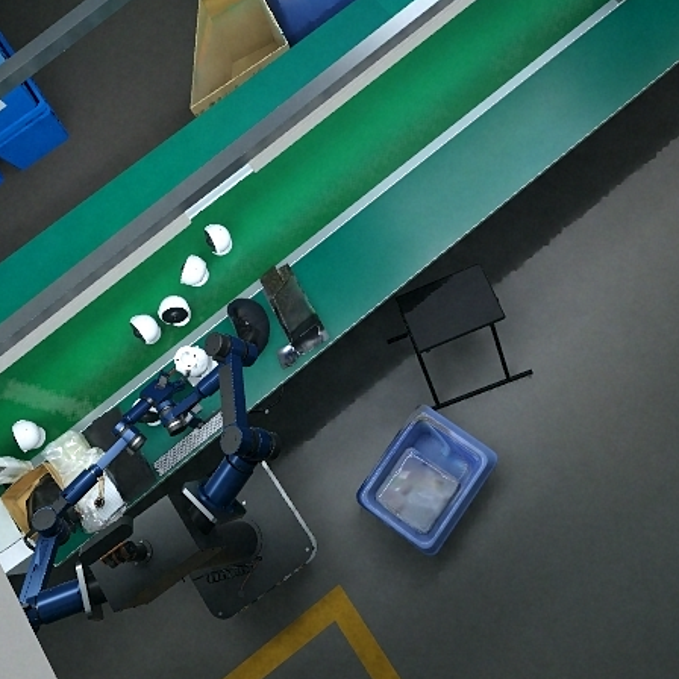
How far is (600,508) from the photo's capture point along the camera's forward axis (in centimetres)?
306.2

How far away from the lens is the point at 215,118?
2.985 m

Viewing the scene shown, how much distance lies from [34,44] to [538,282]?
2411 millimetres

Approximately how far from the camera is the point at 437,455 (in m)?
3.185

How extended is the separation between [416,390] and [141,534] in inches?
63.47

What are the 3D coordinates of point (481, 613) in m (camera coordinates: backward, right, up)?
(-3.041, 0.601, -1.159)

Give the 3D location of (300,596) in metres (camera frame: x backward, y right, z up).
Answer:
(-3.175, -0.170, -1.133)

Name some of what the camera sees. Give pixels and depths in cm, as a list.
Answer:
- cardboard box [25, 487]: 270.8 cm
- blue plastic crate [414, 499]: 303.4 cm

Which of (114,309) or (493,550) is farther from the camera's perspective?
(493,550)

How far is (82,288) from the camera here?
5.094ft

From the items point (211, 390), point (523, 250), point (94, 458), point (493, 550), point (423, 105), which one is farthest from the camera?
point (523, 250)

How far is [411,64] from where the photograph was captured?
2900 millimetres

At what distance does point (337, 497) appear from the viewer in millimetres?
3252

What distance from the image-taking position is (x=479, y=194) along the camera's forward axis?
2714mm

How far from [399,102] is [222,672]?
2.543 meters

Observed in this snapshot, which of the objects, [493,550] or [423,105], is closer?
[423,105]

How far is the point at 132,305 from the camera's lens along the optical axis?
2.840 meters

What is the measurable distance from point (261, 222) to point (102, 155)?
5.050ft
